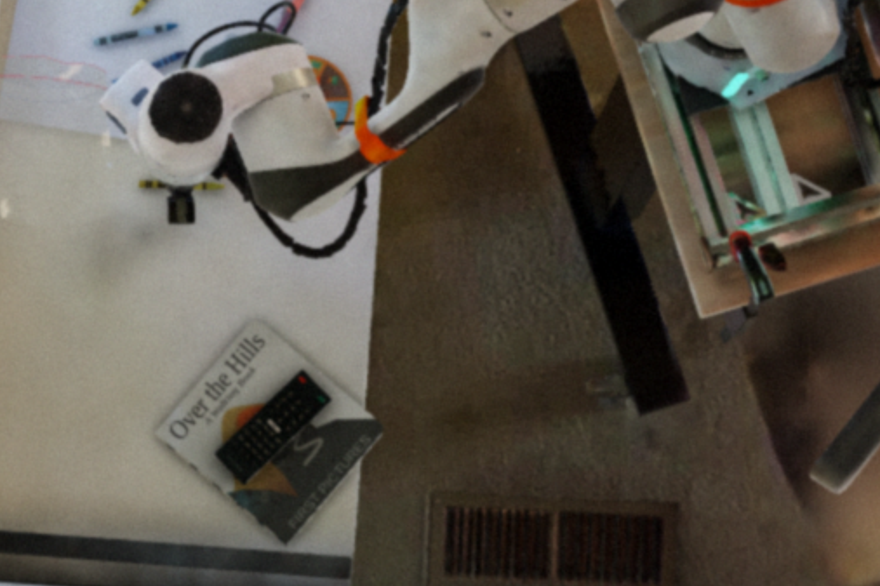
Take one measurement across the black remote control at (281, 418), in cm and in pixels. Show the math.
True size ~ 12.9 cm
Edge pixels: (228, 470), (317, 384)
Size in pixels = sqrt((317 - 228)**2 + (470 - 384)**2) = 124 px
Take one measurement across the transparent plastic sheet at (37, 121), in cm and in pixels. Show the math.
True size ~ 17.7 cm
Edge pixels: (37, 55), (37, 225)
Size in pixels = 225 - 55 = 170 px
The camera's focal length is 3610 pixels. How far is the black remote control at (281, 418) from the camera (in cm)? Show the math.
Distance = focal length * true size / size in pixels = 3610 * 12.9 / 124 = 375.6 cm
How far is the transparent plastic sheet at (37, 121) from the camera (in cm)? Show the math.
Distance = focal length * true size / size in pixels = 3610 * 17.7 / 170 = 375.9 cm
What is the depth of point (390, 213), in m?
4.921
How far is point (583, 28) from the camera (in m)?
4.976
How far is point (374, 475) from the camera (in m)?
4.863
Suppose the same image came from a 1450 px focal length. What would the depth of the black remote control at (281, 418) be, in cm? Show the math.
Distance = focal length * true size / size in pixels = 1450 * 12.9 / 124 = 150.8 cm
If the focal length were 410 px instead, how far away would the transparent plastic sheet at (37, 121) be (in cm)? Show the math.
Distance = focal length * true size / size in pixels = 410 * 17.7 / 170 = 42.7 cm
